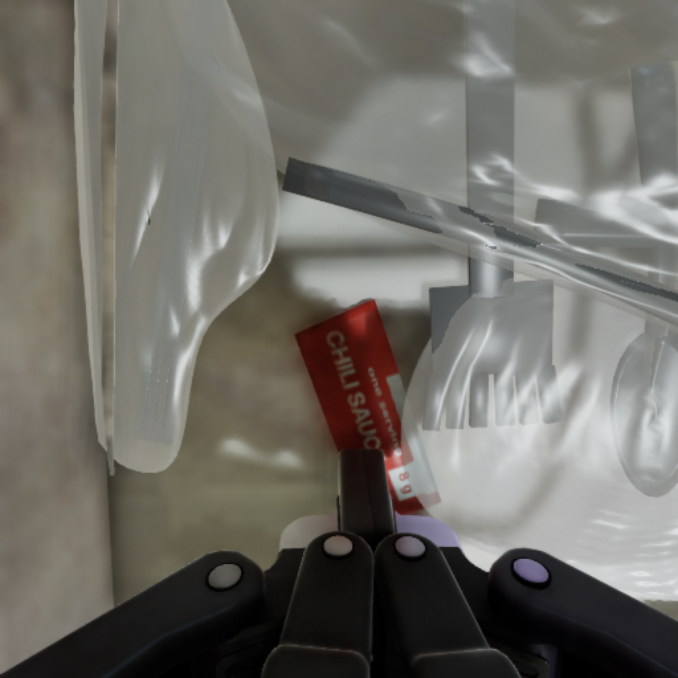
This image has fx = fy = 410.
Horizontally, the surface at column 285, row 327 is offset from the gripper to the left.
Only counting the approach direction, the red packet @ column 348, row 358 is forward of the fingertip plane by 9 mm.
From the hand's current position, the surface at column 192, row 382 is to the left.
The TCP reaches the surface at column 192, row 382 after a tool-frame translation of 50 mm to the left, 26 mm up and 12 mm forward.
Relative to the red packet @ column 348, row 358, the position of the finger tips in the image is lower.
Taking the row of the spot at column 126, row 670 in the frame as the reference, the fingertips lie above it.
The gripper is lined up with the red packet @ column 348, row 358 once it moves 3 mm to the left and 34 mm up.
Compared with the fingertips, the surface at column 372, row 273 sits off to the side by 4 mm to the right.
